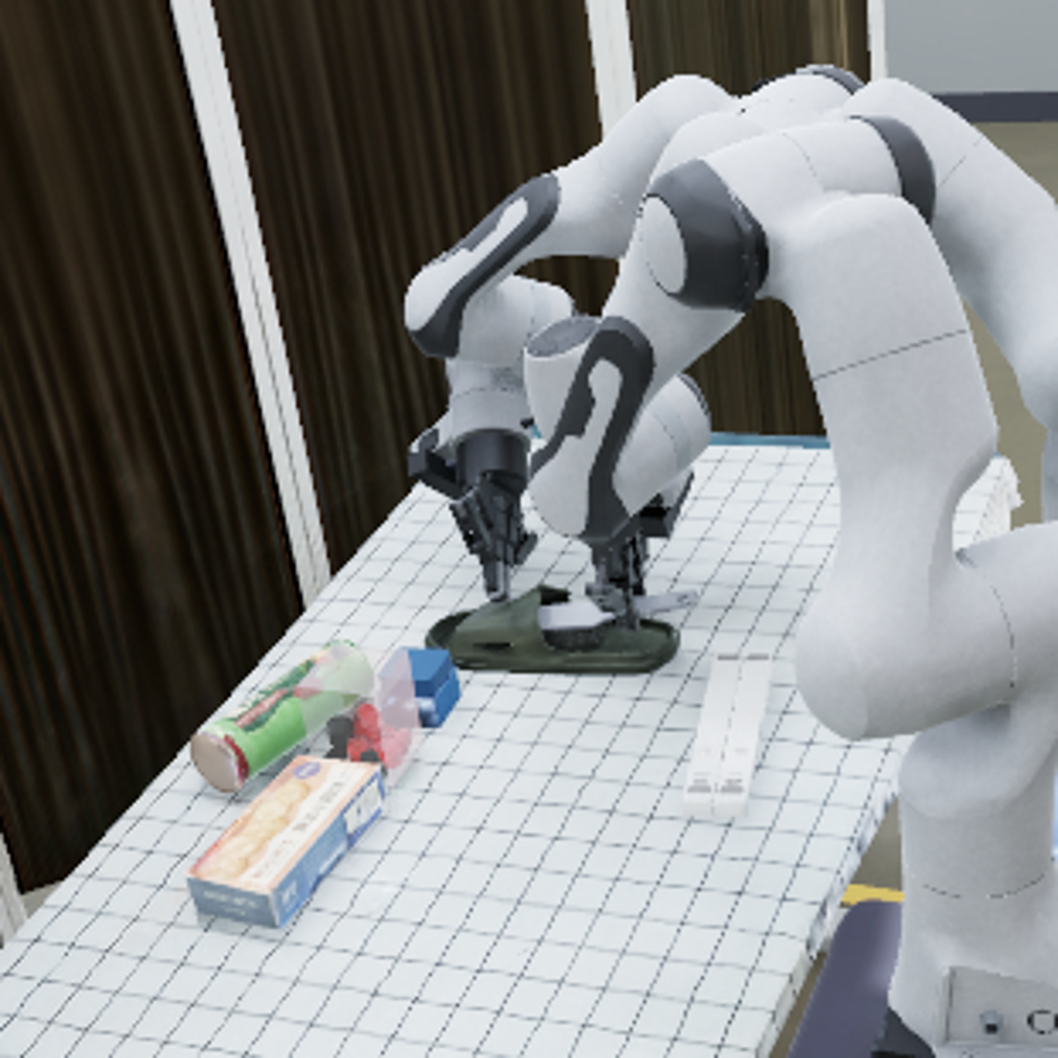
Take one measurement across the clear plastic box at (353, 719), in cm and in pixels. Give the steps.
Real size ≈ 11.0 cm
Endpoints: (306, 728), (417, 709)
Apparent size = √((417 - 306)² + (728 - 709)²) = 113 px
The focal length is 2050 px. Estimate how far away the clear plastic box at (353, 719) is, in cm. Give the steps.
Distance = focal length · real size / apparent size = 2050 · 11.0 / 113 = 199.6 cm
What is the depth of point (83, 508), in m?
2.524
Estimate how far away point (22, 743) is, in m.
2.656
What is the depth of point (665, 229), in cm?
140.9
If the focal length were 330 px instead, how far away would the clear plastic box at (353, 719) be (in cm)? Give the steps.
Distance = focal length · real size / apparent size = 330 · 11.0 / 113 = 32.1 cm
